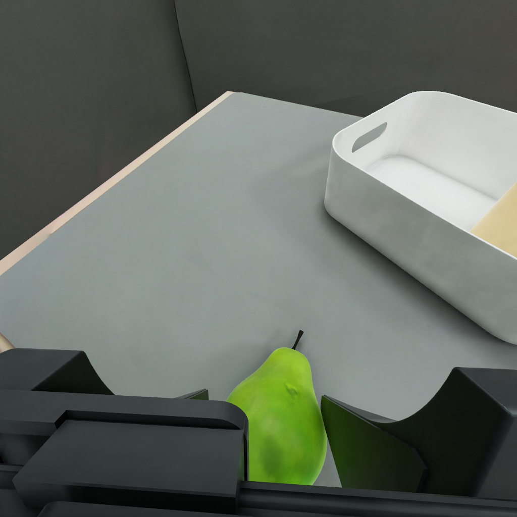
Question: The spot at (374, 153): lateral and vertical shift needed to align the TCP?
[A] 0.158 m left / 0.188 m up
[B] 0.158 m left / 0.188 m down
[C] 0.158 m right / 0.188 m down
[D] 0.158 m right / 0.188 m up
Answer: [D]

Question: The spot at (454, 244): lateral and vertical shift needed to align the TCP?
[A] 0.151 m right / 0.090 m up
[B] 0.151 m left / 0.090 m down
[C] 0.151 m right / 0.090 m down
[D] 0.151 m left / 0.090 m up
Answer: [A]

Question: How far do the fingertips need to slide left or right to match up with the spot at (413, 346)?
[A] 0.138 m right
[B] 0.138 m left
Answer: [A]

Question: After a 0.14 m push forward along its pointing axis, is the end effector still shy of the spot at (413, 346)?
[A] Yes
[B] No
Answer: [B]

Question: The spot at (374, 153): still ahead of the fingertips after they advance 0.2 m in the direction they face?
[A] No
[B] Yes
Answer: [B]

